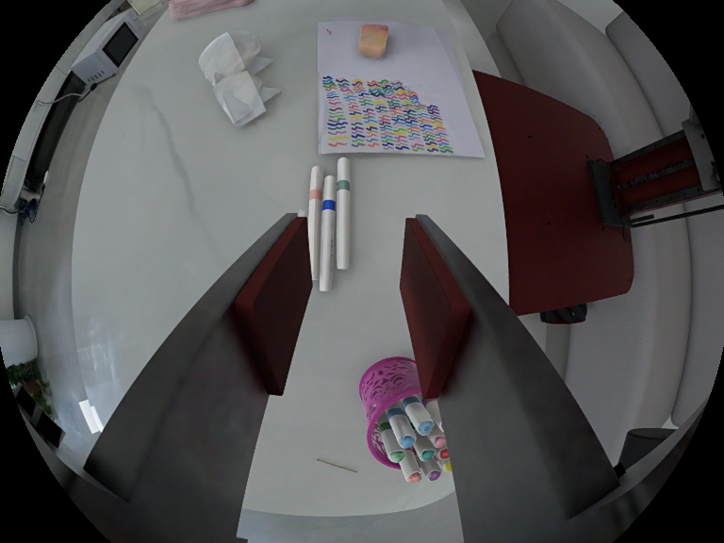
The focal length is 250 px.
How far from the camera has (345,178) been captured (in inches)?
10.37

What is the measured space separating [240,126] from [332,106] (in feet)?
0.39

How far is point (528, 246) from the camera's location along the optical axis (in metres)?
0.40

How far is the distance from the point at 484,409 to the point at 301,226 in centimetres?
5.5

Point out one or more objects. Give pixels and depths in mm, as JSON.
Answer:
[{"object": "paper sheets", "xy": [411, 105], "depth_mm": 287}, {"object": "crumpled white tissue", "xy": [238, 56], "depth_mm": 221}]

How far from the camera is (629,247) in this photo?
1.434 feet

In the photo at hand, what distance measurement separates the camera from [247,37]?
0.732 feet

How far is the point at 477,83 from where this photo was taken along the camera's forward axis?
1.341ft

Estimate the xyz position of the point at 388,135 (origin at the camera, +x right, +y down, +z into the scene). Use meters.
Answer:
(0.033, -0.165, 0.278)

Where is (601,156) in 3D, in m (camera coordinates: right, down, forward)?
(0.687, -0.331, 0.442)

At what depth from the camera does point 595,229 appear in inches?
16.56

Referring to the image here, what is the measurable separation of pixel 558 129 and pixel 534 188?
233mm

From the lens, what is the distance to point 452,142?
0.944 feet

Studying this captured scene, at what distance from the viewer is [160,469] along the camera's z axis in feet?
0.04

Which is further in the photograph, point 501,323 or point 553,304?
point 553,304

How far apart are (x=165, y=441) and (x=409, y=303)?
0.06 metres

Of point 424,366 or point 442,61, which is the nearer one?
point 424,366

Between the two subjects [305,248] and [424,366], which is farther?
[305,248]
